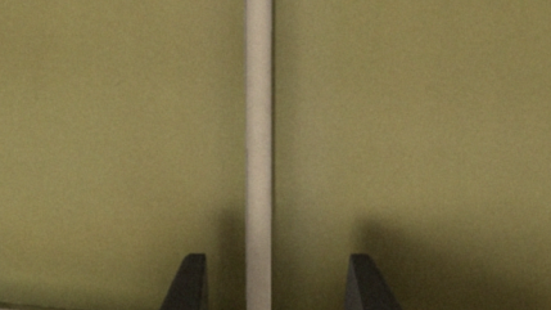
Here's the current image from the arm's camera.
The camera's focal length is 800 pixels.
<question>How far is the point at (263,19) from where the picture was taken?</question>
<answer>13.0 cm or so.</answer>
<question>How far back from the lens is the point at (252,144)?</question>
<answer>Roughly 13.7 cm.</answer>
<question>Depth reading at the point at (373,265)?</question>
<answer>12.5 cm, roughly.</answer>
<question>What is the depth value of the point at (266,111)?</question>
<answer>I'd say 13.5 cm.</answer>
<question>Quick one: depth of the point at (254,179)?</question>
<answer>Estimated at 13.9 cm.</answer>
<question>How far does the point at (253,49) lie from the point of view of this shot?</question>
<answer>Approximately 13.1 cm.</answer>
<question>Compute the norm of the vector from the point at (253,49) to the point at (263,19).</question>
<answer>That's roughly 0.5 cm.</answer>
